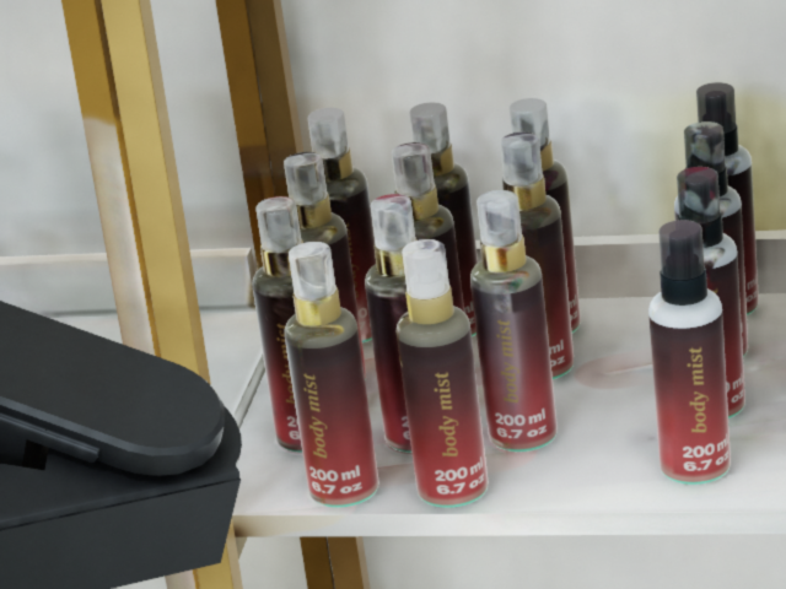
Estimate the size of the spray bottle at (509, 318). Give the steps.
Physical size ≈ 18.5 cm
Opposite edges: (496, 190), (524, 451)
Size in pixels = √((524 − 496)² + (451 − 190)²) = 262 px
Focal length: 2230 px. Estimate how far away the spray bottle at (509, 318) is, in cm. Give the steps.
Depth = focal length × physical size / size in pixels = 2230 × 18.5 / 262 = 157.5 cm
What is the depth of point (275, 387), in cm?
154.2
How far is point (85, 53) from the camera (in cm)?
132.3
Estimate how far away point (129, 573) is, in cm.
117.0
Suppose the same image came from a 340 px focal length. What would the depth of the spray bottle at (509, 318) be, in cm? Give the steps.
Depth = focal length × physical size / size in pixels = 340 × 18.5 / 262 = 24.0 cm
